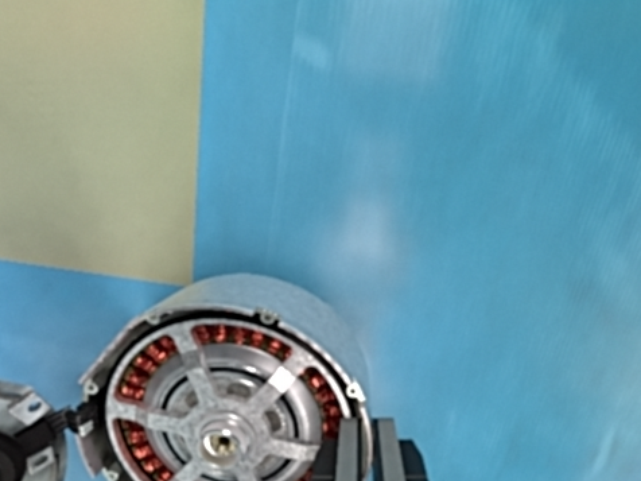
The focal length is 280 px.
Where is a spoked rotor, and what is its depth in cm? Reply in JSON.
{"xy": [241, 435], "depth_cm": 8.9}
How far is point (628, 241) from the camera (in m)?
0.12
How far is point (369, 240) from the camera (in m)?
0.12
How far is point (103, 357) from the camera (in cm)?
8.5
